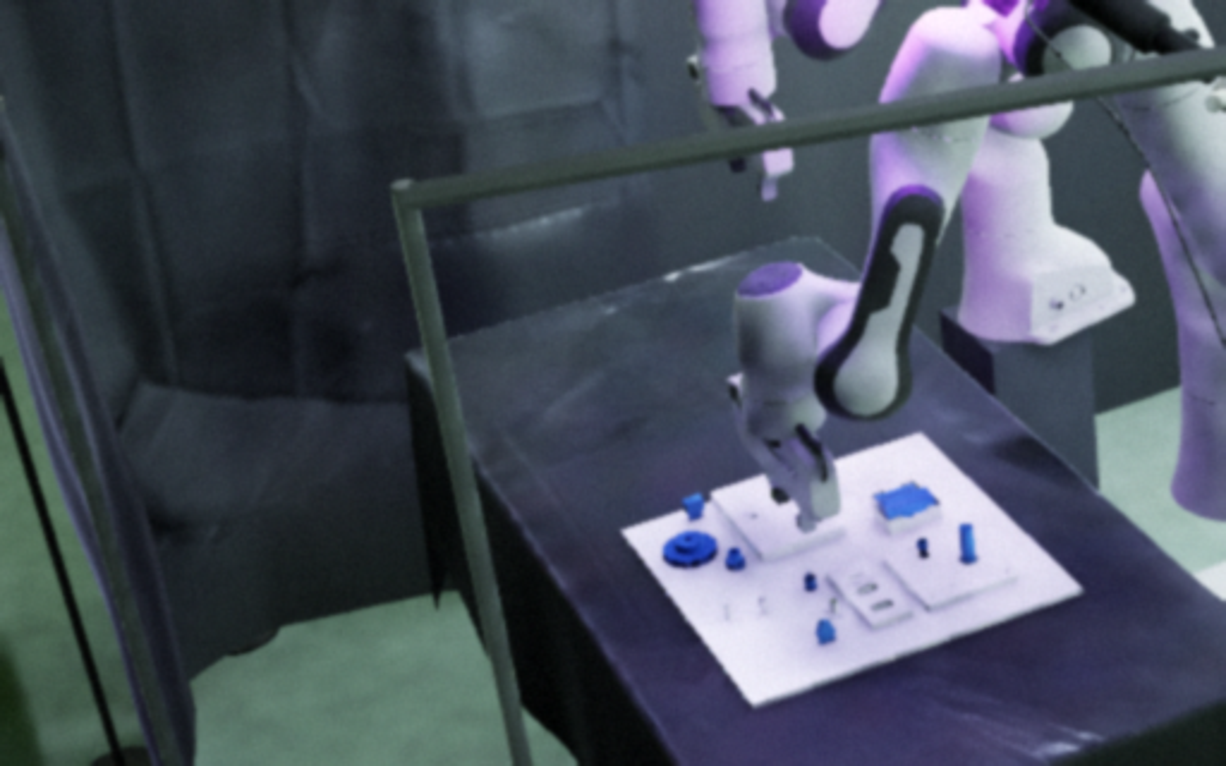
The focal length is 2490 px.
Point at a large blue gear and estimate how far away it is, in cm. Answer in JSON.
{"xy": [678, 554], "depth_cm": 279.6}
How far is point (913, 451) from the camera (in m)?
2.932
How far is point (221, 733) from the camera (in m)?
3.924
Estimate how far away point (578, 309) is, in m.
3.382
